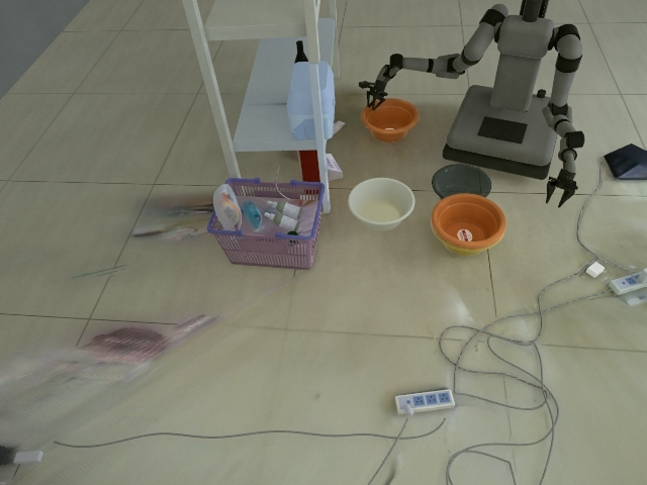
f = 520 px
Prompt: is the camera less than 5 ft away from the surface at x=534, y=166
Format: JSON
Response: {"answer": false}

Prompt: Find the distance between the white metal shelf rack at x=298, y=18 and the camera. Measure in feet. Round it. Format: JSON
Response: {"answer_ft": 6}

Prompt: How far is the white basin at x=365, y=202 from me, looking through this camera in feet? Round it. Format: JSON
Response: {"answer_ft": 8}

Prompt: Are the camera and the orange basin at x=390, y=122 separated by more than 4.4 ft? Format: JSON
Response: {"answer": true}

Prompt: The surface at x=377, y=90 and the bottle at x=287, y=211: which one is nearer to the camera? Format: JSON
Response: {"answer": "bottle at x=287, y=211"}

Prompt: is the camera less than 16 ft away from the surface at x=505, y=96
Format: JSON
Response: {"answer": true}

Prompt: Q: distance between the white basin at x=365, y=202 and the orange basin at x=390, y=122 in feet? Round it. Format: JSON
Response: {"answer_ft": 2}

